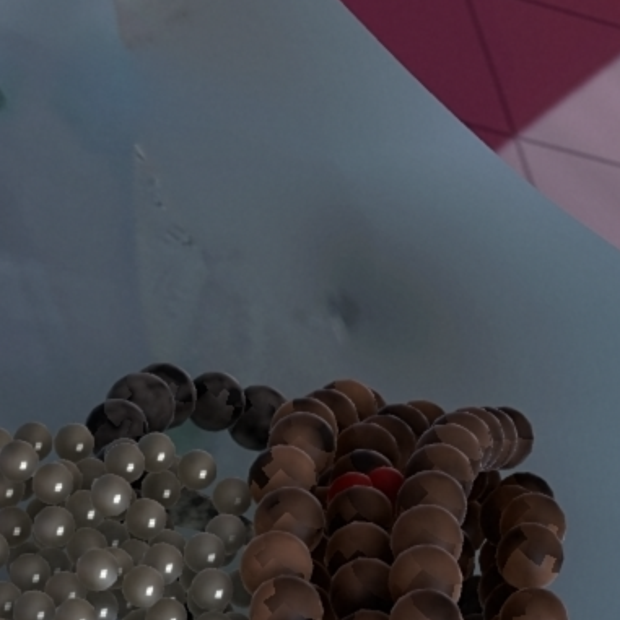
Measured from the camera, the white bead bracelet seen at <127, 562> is 0.387 m away.
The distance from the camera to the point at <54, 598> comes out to 0.383 m.
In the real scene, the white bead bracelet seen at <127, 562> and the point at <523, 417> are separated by 0.082 m, point to point.
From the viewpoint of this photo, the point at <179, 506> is 0.439 m away.
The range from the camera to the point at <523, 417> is 0.448 m.
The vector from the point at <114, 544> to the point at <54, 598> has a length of 0.015 m.
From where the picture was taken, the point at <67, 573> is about 0.384 m away.
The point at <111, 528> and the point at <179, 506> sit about 0.044 m from each other.
